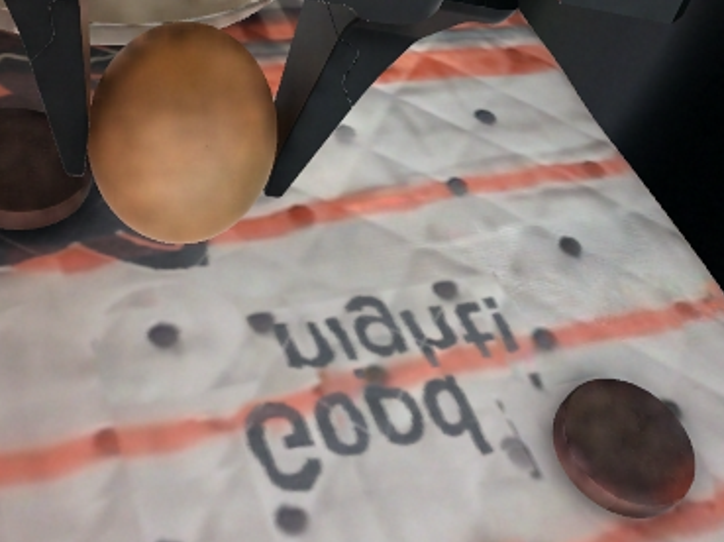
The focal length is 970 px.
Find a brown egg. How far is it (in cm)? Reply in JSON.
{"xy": [169, 83], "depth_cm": 20.7}
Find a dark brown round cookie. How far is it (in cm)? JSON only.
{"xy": [660, 466], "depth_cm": 29.6}
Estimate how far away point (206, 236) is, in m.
0.218
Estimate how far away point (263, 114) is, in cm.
21.9
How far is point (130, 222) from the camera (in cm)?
21.4
